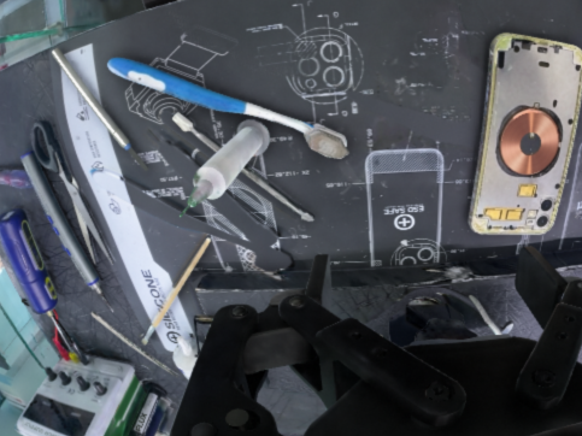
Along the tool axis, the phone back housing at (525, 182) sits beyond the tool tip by 9 cm.
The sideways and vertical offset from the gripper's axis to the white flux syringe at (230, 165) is 10 cm left and 4 cm up.
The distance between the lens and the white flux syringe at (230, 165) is 19 cm.
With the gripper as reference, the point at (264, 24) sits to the left.
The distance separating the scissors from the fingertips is 30 cm.
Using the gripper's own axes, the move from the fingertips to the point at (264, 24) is 9 cm left, 12 cm up and 8 cm forward.
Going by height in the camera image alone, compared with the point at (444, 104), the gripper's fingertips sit lower.
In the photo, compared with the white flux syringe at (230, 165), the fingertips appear lower.
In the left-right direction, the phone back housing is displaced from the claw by 9 cm right.
